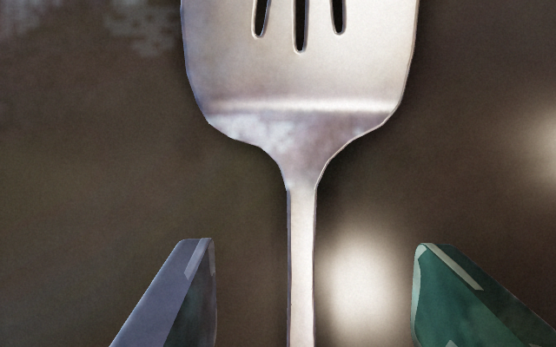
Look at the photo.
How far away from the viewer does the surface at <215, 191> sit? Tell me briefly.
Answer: Approximately 113 millimeters.
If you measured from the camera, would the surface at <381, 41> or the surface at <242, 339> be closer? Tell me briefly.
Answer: the surface at <381, 41>
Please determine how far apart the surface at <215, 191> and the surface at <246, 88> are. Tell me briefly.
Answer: Somewhere around 34 millimeters.
